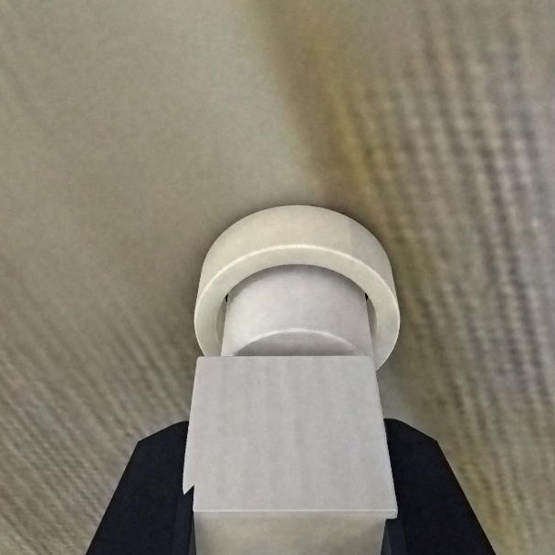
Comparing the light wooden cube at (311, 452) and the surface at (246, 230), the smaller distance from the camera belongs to the light wooden cube at (311, 452).
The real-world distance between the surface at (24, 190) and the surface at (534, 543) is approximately 17.7 cm.
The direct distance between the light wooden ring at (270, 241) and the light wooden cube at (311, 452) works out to 4.5 cm.
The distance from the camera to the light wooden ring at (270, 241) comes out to 13.1 cm.
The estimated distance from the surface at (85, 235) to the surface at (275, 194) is 4.2 cm.
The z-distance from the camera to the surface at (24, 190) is 14.0 cm.
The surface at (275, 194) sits 14.0 cm from the camera.
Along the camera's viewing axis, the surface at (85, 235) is 14.7 cm out.
